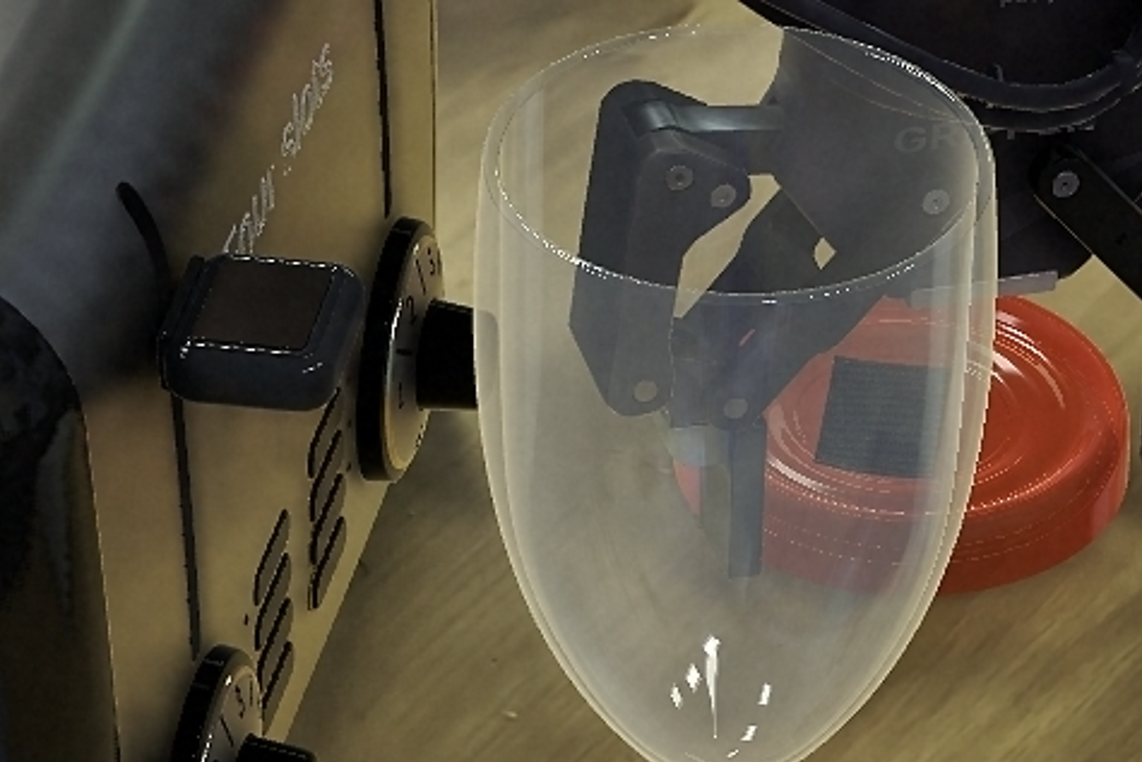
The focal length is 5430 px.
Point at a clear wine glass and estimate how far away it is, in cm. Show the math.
Position in the image: (669, 349)
Opposite edges: (519, 588), (937, 588)
Size in the image = 937 − 519 = 418 px
True size ≈ 6.6 cm
Depth = focal length × true size ÷ size in the image = 5430 × 6.6 ÷ 418 = 85.7 cm
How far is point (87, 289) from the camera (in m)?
0.86
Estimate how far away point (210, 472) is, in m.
0.93
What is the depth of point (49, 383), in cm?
84.1
